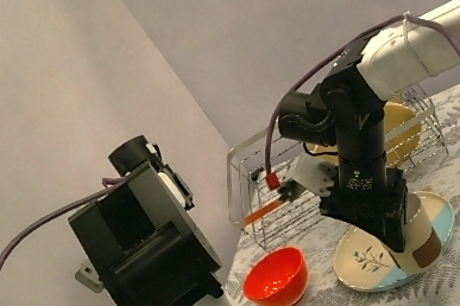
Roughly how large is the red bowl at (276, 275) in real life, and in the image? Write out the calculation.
Actual span: about 10.3 cm
Opposite edges: (256, 304), (304, 256)
Span in the image = sqrt((304 - 256)^2 + (304 - 256)^2) = 68 px
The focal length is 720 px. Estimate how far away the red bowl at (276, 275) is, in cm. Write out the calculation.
Distance from the camera = focal length * actual span / span in the image = 720 * 10.3 / 68 = 109.1 cm
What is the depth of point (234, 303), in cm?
74.9
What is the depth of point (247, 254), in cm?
135.1
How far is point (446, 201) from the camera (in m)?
1.127
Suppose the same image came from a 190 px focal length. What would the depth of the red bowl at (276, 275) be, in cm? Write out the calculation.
Distance from the camera = focal length * actual span / span in the image = 190 * 10.3 / 68 = 28.8 cm
